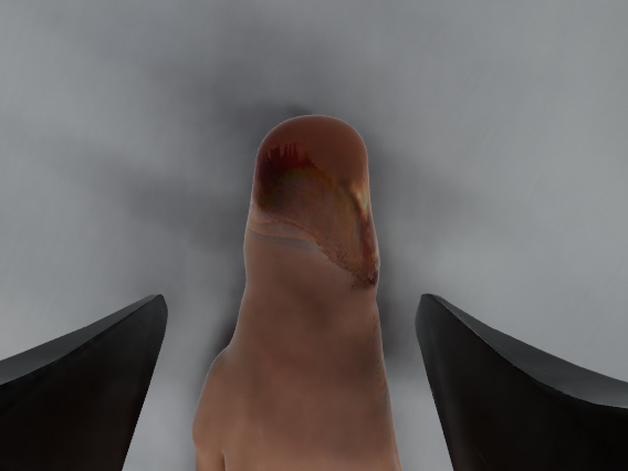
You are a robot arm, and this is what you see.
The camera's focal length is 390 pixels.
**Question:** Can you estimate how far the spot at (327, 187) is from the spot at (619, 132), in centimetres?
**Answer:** around 13.5 centimetres

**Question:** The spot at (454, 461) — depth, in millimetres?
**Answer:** around 114 millimetres

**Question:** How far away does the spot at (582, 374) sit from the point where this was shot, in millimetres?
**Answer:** around 77 millimetres

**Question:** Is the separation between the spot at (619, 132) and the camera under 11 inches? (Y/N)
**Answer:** Y

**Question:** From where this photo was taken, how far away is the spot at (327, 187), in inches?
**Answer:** around 4.2 inches

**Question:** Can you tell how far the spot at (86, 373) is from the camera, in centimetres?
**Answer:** around 9.1 centimetres

